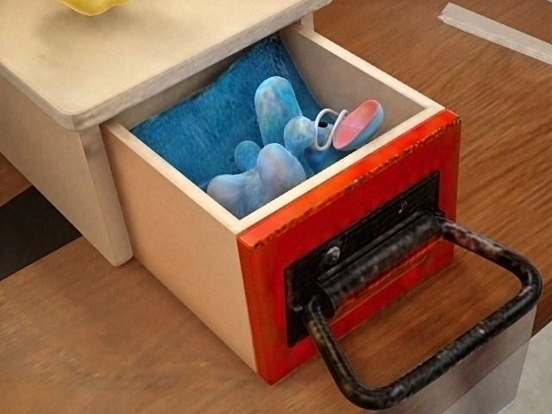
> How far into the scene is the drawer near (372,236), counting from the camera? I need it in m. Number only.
0.392
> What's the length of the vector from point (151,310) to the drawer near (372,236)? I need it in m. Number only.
0.115
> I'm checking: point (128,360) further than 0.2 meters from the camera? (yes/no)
yes
